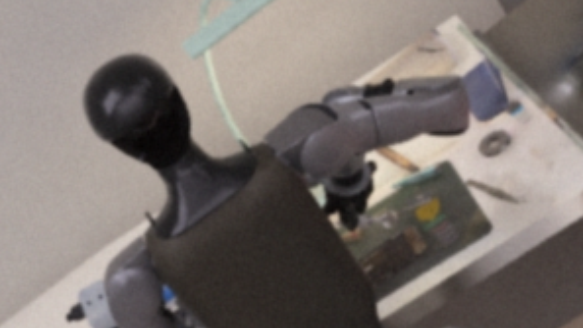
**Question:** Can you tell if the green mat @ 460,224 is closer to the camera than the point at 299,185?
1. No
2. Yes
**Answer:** 1

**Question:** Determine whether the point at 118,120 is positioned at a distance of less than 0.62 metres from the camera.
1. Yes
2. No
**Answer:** 2

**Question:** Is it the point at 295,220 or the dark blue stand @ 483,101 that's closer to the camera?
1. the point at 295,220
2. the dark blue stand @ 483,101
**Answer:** 1

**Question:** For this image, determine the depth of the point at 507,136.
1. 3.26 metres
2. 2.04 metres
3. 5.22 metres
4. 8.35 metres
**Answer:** 2

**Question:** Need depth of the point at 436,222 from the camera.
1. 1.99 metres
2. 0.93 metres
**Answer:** 1

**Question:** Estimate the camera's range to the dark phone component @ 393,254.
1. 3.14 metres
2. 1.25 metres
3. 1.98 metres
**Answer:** 3

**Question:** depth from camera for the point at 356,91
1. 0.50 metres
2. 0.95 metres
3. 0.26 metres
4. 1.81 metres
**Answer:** 4

